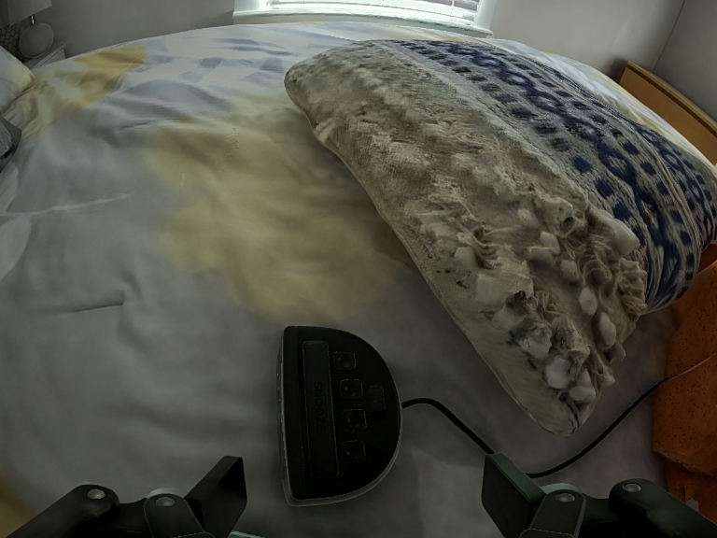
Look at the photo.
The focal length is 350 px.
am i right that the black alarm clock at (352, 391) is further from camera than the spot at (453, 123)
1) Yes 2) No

2) No

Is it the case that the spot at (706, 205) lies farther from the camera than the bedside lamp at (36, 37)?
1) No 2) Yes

1) No

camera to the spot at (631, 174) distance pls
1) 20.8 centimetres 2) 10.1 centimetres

1) 20.8 centimetres

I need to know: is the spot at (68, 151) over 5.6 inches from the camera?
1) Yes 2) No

1) Yes

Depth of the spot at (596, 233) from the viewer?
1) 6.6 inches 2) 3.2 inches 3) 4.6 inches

1) 6.6 inches

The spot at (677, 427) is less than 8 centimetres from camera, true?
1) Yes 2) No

2) No

